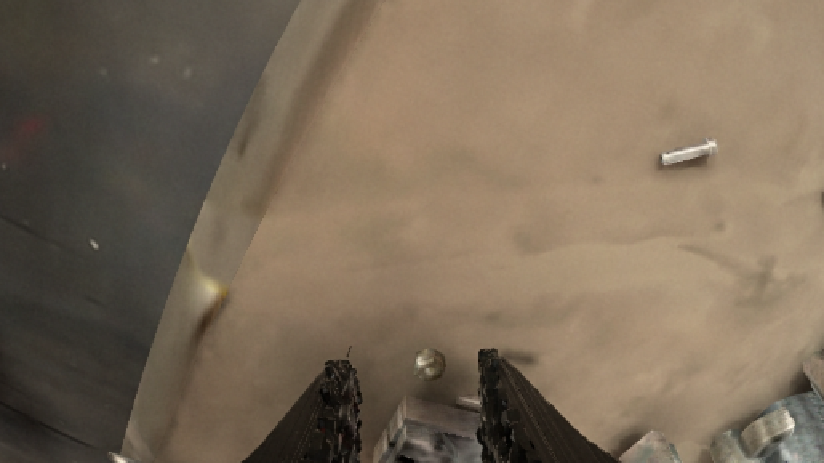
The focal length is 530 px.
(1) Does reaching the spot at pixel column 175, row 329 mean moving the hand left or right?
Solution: left
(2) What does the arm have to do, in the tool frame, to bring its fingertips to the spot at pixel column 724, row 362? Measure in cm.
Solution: right: 8.2, then down: 1.5, then forward: 1.5
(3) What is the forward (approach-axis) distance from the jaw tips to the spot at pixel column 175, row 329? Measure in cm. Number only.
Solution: 2.2
